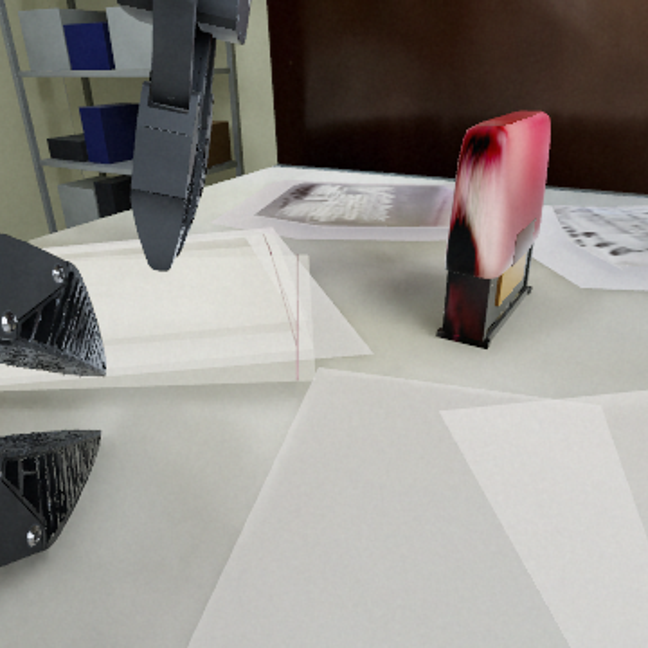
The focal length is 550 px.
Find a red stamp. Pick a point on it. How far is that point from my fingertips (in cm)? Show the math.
Where the fingertips would meet: pixel (90, 402), depth ≈ 19.3 cm
Red stamp: pixel (494, 146), depth ≈ 21.1 cm
Forward = object depth - fingertip depth = 21.1 - 19.3 = 1.8 cm
Right of the fingertips ≈ 14.7 cm
Down from the fingertips ≈ -9.5 cm
Straight-line distance = sqrt(forward^2 + right^2 + down^2) = sqrt(1.8^2 + 14.7^2 + (-9.5)^2) = 17.6 cm
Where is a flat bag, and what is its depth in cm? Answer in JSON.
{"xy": [256, 252], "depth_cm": 34.6}
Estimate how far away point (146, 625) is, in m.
0.129
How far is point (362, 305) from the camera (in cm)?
29.1
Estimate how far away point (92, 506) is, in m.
0.163
